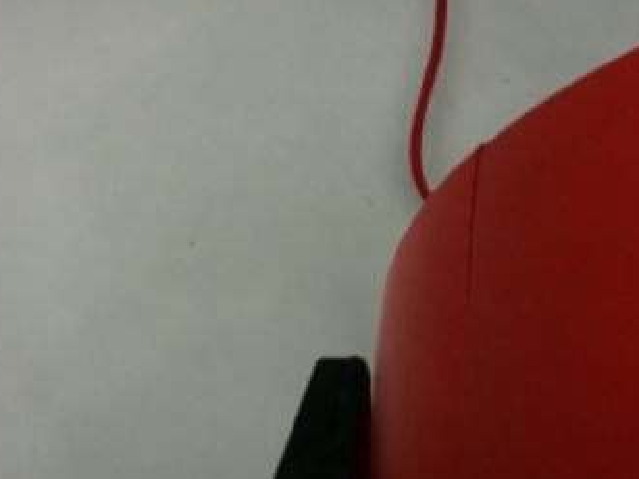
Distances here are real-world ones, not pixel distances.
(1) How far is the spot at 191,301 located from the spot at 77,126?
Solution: ~5.7 centimeters
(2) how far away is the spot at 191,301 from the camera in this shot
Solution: The camera is 40.1 centimeters from the spot at 191,301.
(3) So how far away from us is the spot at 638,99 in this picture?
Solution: The spot at 638,99 sits about 10.8 centimeters away.
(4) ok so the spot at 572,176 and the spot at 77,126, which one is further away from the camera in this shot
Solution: The spot at 77,126 sits farther back.
